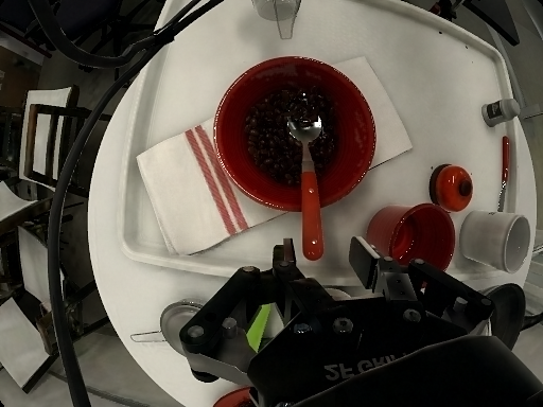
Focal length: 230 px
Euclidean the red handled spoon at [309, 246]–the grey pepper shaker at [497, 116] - 15 inches.
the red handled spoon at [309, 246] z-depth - 7 inches.
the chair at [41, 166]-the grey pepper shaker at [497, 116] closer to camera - The grey pepper shaker.
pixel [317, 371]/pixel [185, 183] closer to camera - Pixel [317, 371].
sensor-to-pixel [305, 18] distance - 10 inches.
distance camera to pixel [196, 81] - 11 inches.
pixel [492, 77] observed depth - 10 inches.
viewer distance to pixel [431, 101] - 10 inches.
